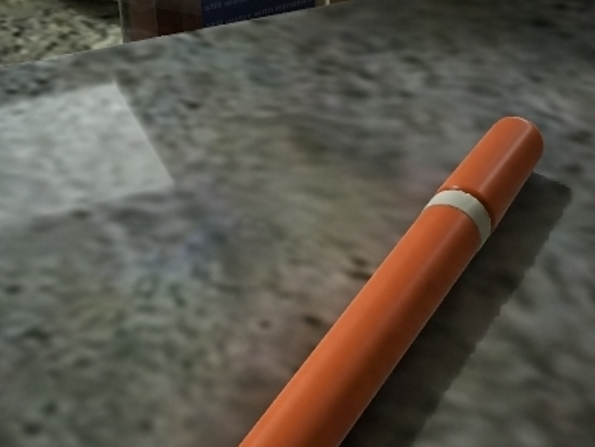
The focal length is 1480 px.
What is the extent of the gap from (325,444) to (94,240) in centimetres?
9.9

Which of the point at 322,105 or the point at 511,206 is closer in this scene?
the point at 511,206

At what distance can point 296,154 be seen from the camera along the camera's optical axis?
0.38 meters

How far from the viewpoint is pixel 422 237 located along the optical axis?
323 mm

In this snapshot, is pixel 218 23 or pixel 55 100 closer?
pixel 55 100

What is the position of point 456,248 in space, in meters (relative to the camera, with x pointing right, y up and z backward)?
(0.035, -0.005, -0.325)

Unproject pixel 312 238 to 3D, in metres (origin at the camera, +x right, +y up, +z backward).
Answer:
(0.003, -0.004, -0.351)

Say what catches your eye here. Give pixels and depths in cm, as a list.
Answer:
- orange pen [414,297]: 31.0 cm

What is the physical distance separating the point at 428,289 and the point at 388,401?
0.085ft

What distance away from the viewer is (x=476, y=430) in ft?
0.97

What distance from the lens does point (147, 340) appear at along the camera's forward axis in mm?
323

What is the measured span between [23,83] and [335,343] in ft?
0.52

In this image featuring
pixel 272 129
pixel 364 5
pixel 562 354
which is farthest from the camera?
pixel 364 5

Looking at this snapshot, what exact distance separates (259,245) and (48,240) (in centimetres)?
5.1

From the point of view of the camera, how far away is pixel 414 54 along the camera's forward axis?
0.42 metres

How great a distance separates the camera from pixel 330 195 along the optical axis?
36.5cm

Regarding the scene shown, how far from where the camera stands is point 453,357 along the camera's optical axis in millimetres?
315

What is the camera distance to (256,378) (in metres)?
0.31
